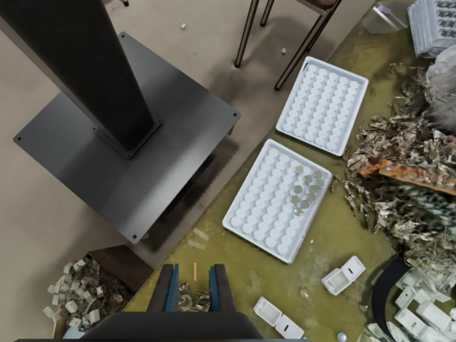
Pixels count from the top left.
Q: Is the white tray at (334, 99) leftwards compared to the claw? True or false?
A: False.
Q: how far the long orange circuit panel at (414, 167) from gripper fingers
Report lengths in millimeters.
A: 282 mm.
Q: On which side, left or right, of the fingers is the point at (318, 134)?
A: Right.
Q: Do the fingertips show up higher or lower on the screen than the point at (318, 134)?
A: Lower.
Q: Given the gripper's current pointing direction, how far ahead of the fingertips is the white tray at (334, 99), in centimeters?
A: 21.4 cm.
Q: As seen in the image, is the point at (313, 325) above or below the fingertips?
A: Below.
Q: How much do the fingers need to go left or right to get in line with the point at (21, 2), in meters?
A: 0.217 m left.
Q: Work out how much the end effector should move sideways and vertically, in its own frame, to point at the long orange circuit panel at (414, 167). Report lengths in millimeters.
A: 244 mm right, 55 mm up.
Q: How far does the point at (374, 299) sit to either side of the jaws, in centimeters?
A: 20.7 cm right.
